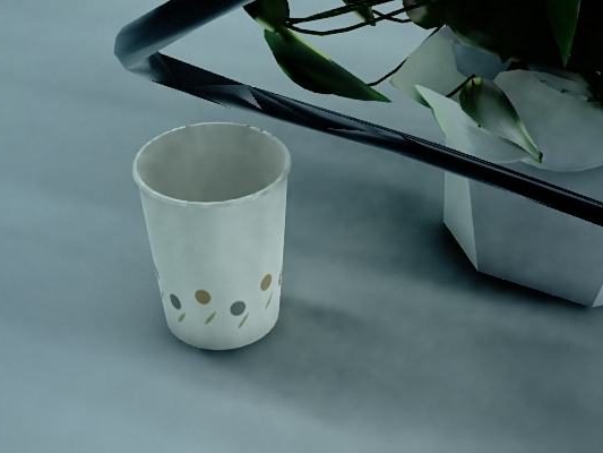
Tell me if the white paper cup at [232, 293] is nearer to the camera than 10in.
No.
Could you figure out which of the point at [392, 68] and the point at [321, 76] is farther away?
The point at [392, 68].
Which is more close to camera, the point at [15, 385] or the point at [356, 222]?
The point at [15, 385].
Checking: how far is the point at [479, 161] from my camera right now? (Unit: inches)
9.7in.
